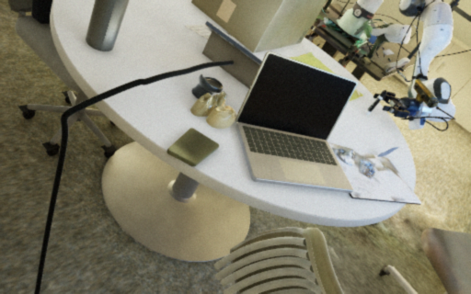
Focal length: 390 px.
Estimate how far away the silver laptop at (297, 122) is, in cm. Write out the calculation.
True span ≈ 33.5 cm
Endpoints: (290, 186), (305, 63)
Apparent span = √((305 − 290)² + (186 − 63)²) = 124 px
Distance = focal length × true span ÷ apparent span = 390 × 33.5 ÷ 124 = 105.4 cm
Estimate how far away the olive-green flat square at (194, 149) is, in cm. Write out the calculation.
True span ≈ 7.7 cm
Endpoints: (181, 136), (204, 159)
Apparent span = √((204 − 181)² + (159 − 136)²) = 33 px
Distance = focal length × true span ÷ apparent span = 390 × 7.7 ÷ 33 = 91.0 cm
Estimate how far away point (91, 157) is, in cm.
172.1
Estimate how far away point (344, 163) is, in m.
1.172
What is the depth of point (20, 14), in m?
1.435
